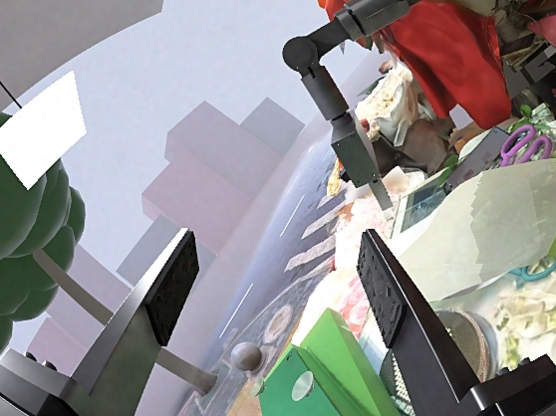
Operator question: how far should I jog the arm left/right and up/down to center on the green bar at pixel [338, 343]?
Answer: Needs 3.5 in to the right and 11.3 in down to point at the green bar at pixel [338, 343].
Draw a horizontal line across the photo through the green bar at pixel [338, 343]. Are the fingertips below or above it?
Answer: The fingertips appear above the green bar at pixel [338, 343] in the photo.
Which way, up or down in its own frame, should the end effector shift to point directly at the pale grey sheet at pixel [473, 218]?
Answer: In the tool frame, pointing straight at the pale grey sheet at pixel [473, 218] requires the gripper to move down.
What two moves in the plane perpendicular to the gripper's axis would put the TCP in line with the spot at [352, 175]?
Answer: The in-plane displacement from the gripper axis to the spot at [352, 175] amounts to 4.3 in to the right and 1.7 in down.
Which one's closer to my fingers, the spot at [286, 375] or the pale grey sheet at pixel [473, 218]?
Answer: the pale grey sheet at pixel [473, 218]
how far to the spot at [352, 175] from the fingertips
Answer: The spot at [352, 175] is 12.3 in away.
